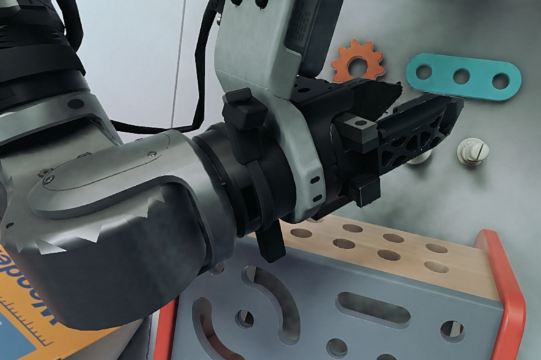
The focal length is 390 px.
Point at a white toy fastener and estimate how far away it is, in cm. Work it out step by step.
Position in the image: (467, 149)
Edge pixels: (461, 141), (482, 162)
Size in the image = sqrt((482 - 461)^2 + (162 - 141)^2) = 30 px
Physical size ≈ 2.8 cm
Depth = focal length * physical size / size in the image = 390 * 2.8 / 30 = 36.4 cm
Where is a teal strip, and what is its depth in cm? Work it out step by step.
Position in the image: (443, 79)
Edge pixels: (405, 71), (521, 83)
Size in the image = sqrt((521 - 405)^2 + (83 - 71)^2) = 117 px
Physical size ≈ 10.5 cm
Depth = focal length * physical size / size in the image = 390 * 10.5 / 117 = 35.0 cm
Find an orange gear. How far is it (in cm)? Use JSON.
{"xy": [373, 64], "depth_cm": 39.0}
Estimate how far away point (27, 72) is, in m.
0.151
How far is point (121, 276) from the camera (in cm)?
13.1
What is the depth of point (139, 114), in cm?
47.4
